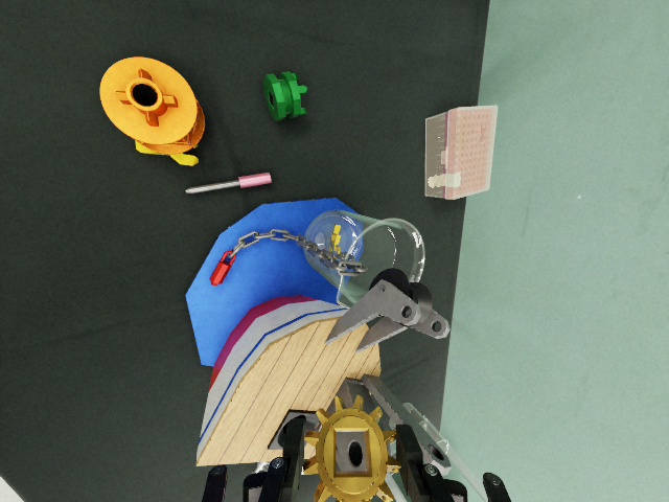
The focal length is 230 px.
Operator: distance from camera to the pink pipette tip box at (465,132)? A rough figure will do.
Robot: 12 inches
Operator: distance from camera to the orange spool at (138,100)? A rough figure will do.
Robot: 7 inches
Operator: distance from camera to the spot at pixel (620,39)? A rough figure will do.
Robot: 16 inches
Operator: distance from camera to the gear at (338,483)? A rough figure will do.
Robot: 4 inches
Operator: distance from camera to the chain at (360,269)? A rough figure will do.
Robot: 7 inches
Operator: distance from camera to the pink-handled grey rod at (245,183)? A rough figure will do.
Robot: 9 inches
